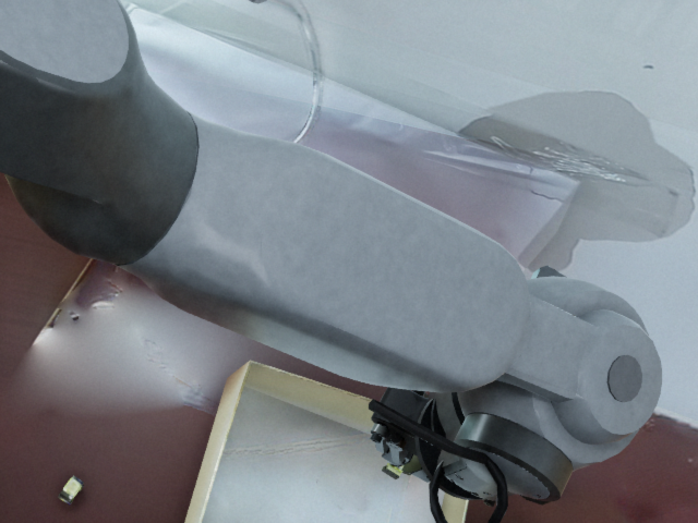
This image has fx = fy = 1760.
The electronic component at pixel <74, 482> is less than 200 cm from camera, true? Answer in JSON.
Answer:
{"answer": true}
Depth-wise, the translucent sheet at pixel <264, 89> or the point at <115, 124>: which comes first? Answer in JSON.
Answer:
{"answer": "point at <115, 124>"}
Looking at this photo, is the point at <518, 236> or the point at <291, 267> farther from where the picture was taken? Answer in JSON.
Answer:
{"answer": "point at <518, 236>"}
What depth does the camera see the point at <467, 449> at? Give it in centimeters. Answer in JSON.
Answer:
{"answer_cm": 82.5}
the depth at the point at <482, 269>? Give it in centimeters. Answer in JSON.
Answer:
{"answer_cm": 76.8}
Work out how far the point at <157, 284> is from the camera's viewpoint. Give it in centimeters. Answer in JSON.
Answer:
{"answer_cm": 73.1}
